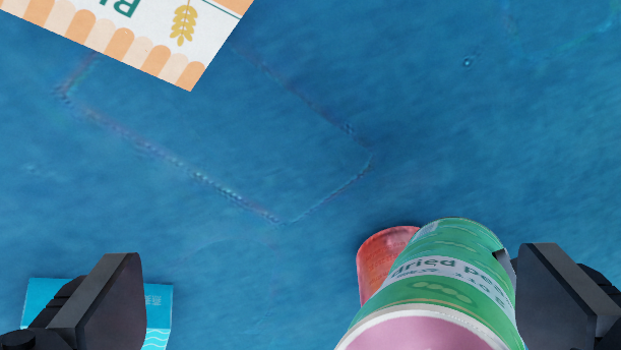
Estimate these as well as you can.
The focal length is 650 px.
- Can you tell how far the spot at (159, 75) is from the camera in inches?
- Around 16.4 inches
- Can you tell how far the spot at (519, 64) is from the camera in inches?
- Around 20.1 inches
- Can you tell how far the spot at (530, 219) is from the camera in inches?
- Around 26.0 inches
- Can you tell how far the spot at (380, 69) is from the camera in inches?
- Around 19.5 inches
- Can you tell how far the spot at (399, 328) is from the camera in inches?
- Around 8.4 inches
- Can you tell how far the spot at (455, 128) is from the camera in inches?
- Around 21.8 inches
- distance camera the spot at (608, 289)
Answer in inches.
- Around 5.1 inches
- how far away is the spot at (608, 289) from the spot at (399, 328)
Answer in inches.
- Around 3.7 inches
